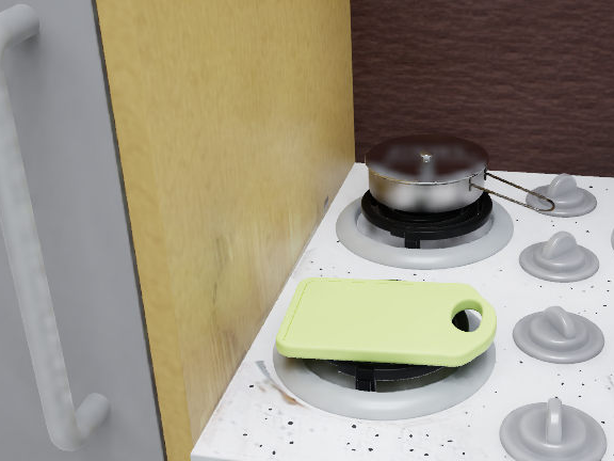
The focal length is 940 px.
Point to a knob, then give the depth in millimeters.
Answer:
[581, 339], 535 millimeters

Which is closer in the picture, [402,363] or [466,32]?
[402,363]

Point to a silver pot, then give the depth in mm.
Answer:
[438, 200], 649 mm

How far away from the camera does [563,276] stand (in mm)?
606

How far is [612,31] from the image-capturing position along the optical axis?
0.697m

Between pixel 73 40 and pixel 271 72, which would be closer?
pixel 73 40

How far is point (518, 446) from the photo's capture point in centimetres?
46.3

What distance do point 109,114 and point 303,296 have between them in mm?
190

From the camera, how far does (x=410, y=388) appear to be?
1.679ft

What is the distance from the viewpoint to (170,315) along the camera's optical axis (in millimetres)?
446

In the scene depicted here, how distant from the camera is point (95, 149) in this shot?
0.416 m

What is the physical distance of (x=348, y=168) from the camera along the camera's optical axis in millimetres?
780

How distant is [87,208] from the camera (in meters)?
0.432

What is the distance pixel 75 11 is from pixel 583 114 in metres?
0.465

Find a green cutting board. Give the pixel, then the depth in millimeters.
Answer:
(384, 330), 516 millimeters

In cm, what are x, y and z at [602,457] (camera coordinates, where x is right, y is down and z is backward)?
(14.5, 11.1, -45.6)

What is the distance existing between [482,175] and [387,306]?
6.76 inches

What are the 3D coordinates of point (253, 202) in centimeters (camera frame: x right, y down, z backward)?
(-3.1, -1.6, -54.6)

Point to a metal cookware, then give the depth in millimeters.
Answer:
[445, 158], 685 millimeters

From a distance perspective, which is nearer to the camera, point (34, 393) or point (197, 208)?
point (197, 208)

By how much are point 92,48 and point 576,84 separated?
44.6 cm
